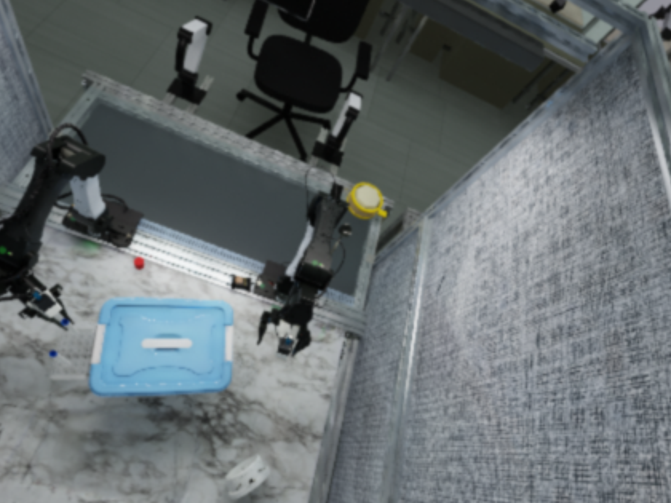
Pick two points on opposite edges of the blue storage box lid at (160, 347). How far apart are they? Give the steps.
True size ≈ 24.2 cm
Edge pixels: (160, 299), (160, 395)
Size in the image = 395 - 299 = 96 px
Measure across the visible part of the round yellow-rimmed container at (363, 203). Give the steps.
True size ≈ 13.8 cm
Edge pixels: (364, 183), (367, 218)
Size in the image = √((367 - 364)² + (218 - 183)²) = 35 px
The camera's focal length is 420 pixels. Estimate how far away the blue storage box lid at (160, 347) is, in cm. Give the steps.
Distance = focal length · true size / size in the image = 420 · 24.2 / 96 = 105.9 cm
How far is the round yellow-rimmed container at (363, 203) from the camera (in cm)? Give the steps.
Distance = focal length · true size / size in the image = 420 · 13.8 / 35 = 165.6 cm
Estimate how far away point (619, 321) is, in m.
0.553
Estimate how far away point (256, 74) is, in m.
2.202
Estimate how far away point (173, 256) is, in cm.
136.3
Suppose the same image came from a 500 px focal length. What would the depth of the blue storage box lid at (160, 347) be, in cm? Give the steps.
Distance = focal length · true size / size in the image = 500 · 24.2 / 96 = 126.0 cm
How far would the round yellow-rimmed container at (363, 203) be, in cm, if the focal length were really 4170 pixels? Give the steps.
Distance = focal length · true size / size in the image = 4170 · 13.8 / 35 = 1644.2 cm
